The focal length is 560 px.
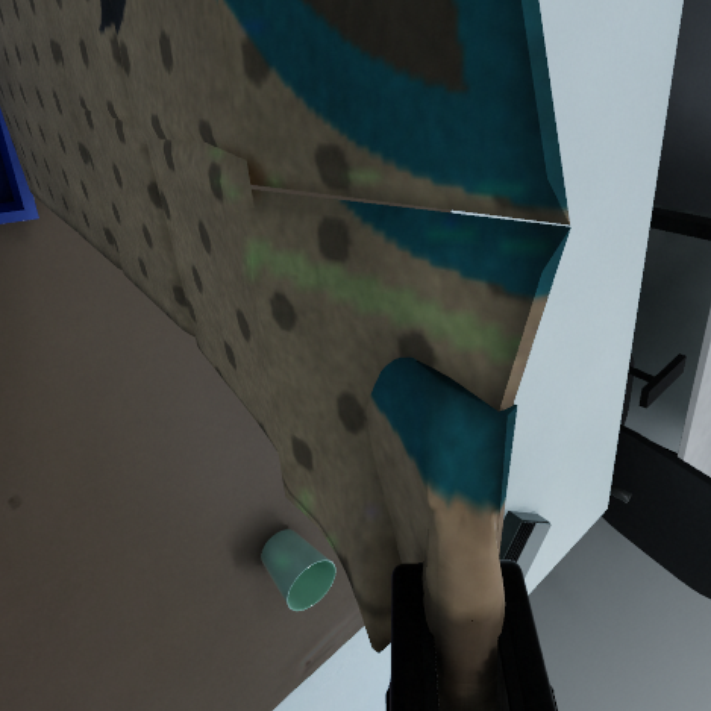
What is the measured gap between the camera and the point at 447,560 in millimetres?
84

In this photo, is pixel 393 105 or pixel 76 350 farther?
pixel 76 350

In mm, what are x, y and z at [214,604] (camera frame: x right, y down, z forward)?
(-185, 331, 777)

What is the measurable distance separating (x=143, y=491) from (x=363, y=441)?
0.591m

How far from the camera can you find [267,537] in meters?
0.794

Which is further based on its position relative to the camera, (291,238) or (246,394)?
(246,394)

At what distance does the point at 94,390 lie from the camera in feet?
1.855

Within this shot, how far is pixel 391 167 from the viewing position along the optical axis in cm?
8.6

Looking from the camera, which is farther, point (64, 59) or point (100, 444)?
point (100, 444)

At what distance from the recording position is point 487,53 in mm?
69

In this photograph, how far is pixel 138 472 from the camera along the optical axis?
630 millimetres

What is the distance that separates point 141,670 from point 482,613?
2.627ft

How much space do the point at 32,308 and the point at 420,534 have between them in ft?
1.653

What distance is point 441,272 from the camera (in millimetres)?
86

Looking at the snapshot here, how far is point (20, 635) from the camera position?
0.617 m

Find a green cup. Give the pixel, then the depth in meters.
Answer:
[290, 557], 0.755 meters

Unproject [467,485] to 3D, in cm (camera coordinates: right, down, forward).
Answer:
(1.8, 2.1, 9.0)

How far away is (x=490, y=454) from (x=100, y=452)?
22.92 inches
